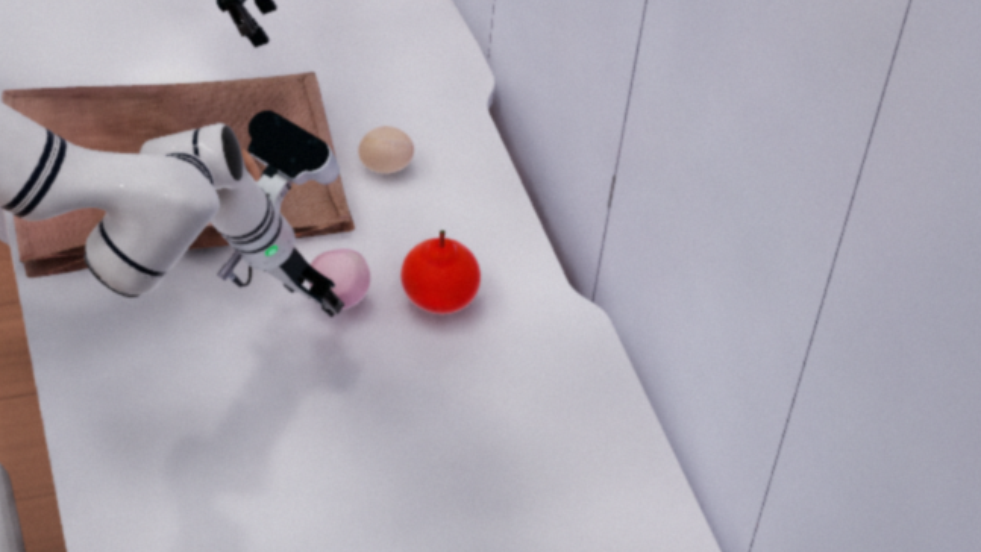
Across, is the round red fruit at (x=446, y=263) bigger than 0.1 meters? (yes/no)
no
